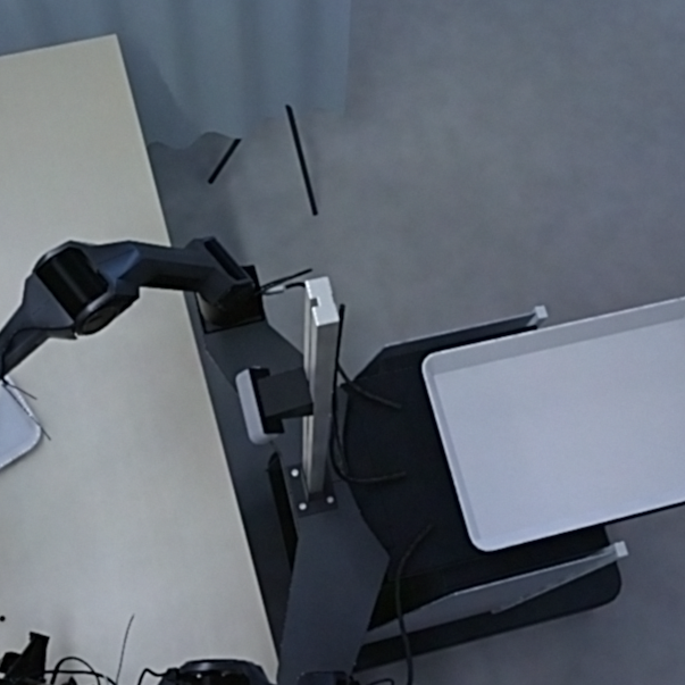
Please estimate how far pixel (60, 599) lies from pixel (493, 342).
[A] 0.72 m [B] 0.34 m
A
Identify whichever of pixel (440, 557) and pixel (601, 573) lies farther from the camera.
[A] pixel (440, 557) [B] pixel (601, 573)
B
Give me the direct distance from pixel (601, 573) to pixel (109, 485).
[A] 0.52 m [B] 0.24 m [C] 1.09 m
C
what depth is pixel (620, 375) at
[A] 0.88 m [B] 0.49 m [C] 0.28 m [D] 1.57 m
D
